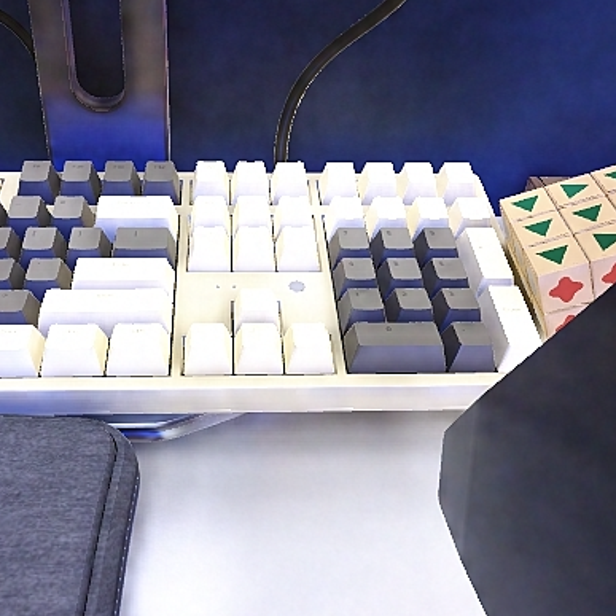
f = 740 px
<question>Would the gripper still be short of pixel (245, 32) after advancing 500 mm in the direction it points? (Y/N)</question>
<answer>N</answer>
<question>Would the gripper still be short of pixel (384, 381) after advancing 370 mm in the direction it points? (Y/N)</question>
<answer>N</answer>
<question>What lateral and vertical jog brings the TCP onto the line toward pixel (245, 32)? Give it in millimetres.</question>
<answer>2 to the right and 61 up</answer>
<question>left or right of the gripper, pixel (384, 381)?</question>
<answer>right</answer>
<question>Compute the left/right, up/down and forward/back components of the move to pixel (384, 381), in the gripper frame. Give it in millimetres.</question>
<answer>56 to the right, 62 down and 156 forward</answer>
